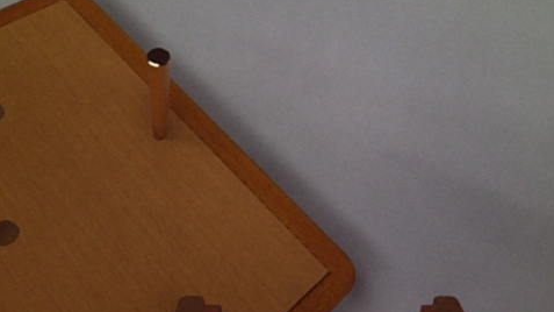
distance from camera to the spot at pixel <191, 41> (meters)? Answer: The picture puts the spot at pixel <191, 41> at a depth of 0.222 meters.
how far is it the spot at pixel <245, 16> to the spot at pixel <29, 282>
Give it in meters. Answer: Between the spot at pixel <245, 16> and the spot at pixel <29, 282>, the distance is 0.124 meters.
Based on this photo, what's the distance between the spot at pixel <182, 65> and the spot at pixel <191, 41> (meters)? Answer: The Euclidean distance from the spot at pixel <182, 65> to the spot at pixel <191, 41> measures 0.011 meters.
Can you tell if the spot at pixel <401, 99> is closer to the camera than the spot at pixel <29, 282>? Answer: Nope.
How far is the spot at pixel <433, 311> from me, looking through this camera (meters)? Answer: The spot at pixel <433, 311> has a depth from the camera of 0.092 meters.
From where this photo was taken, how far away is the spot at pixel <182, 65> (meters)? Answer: Along the camera's viewing axis, the spot at pixel <182, 65> is 0.223 meters out.
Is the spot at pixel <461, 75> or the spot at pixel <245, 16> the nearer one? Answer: Depth-wise, of the spot at pixel <461, 75> and the spot at pixel <245, 16>, the nearer is the spot at pixel <461, 75>.
